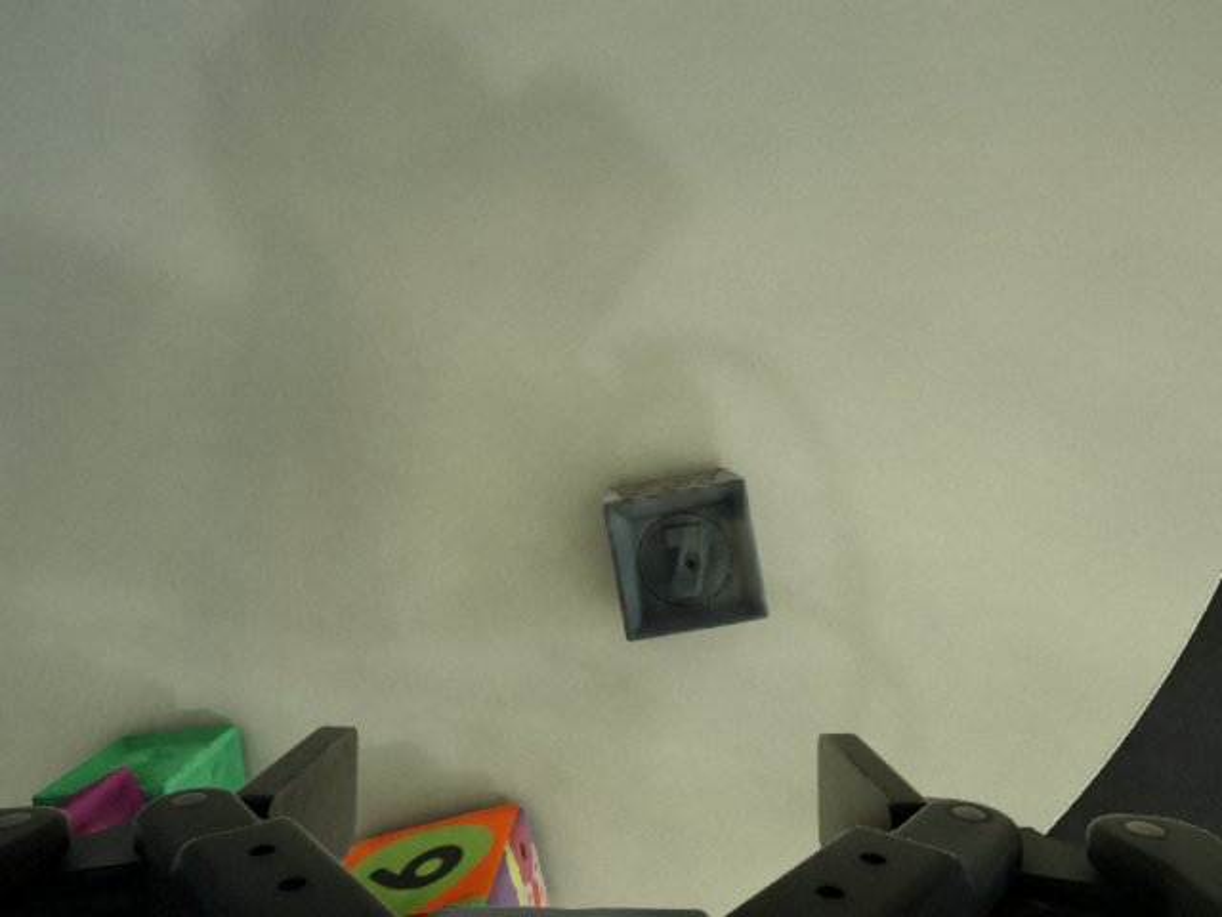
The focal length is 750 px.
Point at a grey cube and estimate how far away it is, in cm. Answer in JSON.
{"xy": [682, 526], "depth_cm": 28.8}
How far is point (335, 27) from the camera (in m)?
0.327
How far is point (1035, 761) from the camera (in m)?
0.346
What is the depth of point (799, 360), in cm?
33.5
